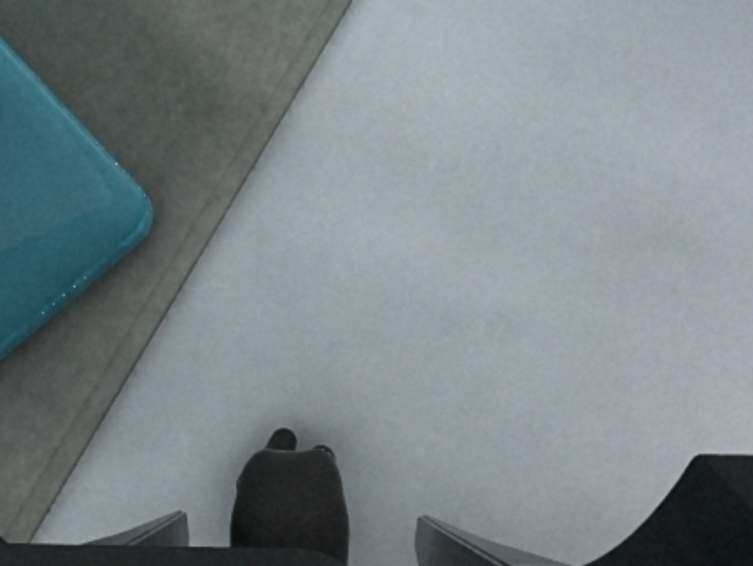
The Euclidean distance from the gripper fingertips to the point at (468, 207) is 12.7 cm.
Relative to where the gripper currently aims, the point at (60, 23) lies 9.9 cm left and 12.3 cm up.
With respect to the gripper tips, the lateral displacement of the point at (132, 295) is 6.1 cm left.
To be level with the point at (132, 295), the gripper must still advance 6.4 cm.
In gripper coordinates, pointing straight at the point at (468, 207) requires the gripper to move up.
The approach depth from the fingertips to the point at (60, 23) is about 13.5 cm.
